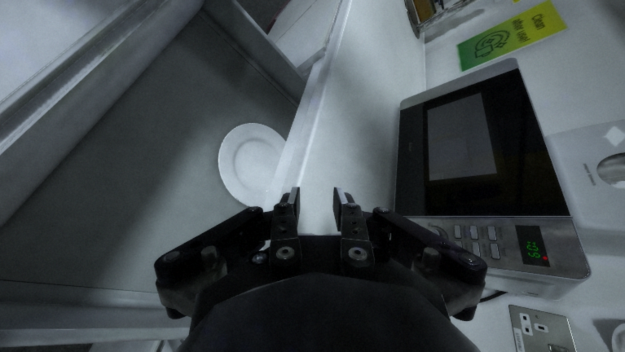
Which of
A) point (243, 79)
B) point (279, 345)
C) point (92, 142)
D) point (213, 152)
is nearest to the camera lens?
point (279, 345)

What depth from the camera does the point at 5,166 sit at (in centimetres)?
14.7

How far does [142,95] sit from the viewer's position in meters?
0.304

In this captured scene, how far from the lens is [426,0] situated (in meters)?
1.007

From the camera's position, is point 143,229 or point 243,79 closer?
point 143,229

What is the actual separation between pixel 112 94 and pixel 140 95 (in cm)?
5.4

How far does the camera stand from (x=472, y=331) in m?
0.479

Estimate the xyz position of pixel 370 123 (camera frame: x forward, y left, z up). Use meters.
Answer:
(0.433, -0.129, 0.117)

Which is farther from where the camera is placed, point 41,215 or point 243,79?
point 243,79

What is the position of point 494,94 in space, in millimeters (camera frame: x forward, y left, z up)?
(405, -379, 169)

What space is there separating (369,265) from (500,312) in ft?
2.154

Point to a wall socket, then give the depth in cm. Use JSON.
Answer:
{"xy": [544, 323], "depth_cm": 41.5}

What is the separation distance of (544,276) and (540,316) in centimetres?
30.6

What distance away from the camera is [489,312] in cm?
47.4

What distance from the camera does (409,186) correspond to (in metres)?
0.432

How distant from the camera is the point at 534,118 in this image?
34.0 centimetres

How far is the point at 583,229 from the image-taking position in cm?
37.2

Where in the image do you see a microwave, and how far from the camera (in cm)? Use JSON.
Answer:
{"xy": [512, 196], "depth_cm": 31.0}

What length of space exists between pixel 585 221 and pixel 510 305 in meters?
0.243
